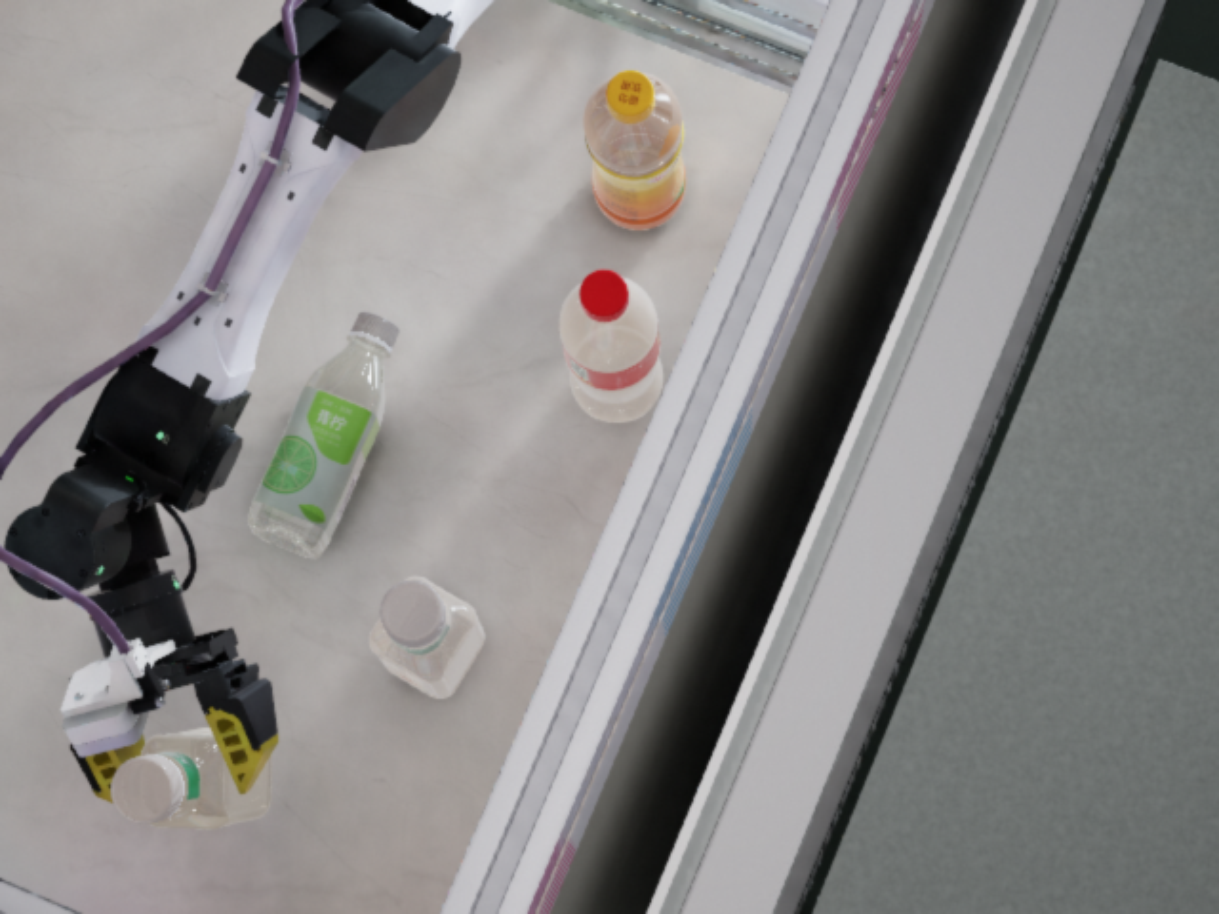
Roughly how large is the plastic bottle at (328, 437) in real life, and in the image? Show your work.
True size ~ 15.3 cm
Edge pixels: (280, 546), (373, 337)
Size in the image = sqrt((373 - 280)**2 + (546 - 337)**2) = 229 px
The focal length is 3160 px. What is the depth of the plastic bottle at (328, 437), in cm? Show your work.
Distance = focal length * true size / size in the image = 3160 * 15.3 / 229 = 211.1 cm
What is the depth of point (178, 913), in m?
2.078
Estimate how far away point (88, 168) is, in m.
2.186
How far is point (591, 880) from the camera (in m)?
1.279
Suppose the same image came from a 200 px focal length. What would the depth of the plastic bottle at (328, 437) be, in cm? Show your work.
Distance = focal length * true size / size in the image = 200 * 15.3 / 229 = 13.4 cm
